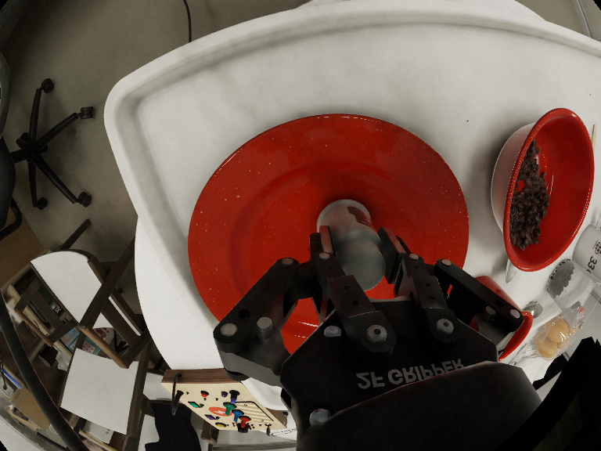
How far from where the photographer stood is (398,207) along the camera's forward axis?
209 millimetres

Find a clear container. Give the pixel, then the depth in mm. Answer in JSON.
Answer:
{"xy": [574, 294], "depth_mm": 199}

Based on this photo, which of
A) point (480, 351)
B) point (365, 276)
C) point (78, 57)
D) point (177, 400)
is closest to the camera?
point (480, 351)

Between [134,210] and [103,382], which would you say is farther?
[134,210]

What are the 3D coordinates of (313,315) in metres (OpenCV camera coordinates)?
(0.014, 0.096, 0.260)

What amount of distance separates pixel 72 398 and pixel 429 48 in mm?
1422

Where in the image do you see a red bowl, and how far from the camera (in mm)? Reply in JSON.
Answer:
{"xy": [566, 214], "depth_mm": 176}

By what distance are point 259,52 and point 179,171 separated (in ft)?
0.382

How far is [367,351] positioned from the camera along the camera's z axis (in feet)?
0.224

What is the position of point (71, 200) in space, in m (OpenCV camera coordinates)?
(-1.059, -0.114, 0.838)

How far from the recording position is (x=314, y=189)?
0.202 metres

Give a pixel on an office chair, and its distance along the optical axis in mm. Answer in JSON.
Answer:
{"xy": [36, 146], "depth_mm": 658}

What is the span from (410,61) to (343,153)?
0.317 feet

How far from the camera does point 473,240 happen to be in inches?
8.94

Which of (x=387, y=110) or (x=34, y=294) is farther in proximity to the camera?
(x=34, y=294)

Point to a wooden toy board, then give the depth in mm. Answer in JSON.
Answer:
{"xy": [213, 399], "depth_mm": 317}

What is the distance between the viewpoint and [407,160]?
176mm

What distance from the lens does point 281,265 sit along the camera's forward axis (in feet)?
0.395

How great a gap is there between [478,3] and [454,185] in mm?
186

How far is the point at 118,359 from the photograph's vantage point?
1.853 ft

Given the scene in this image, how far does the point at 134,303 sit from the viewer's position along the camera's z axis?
4.016 ft
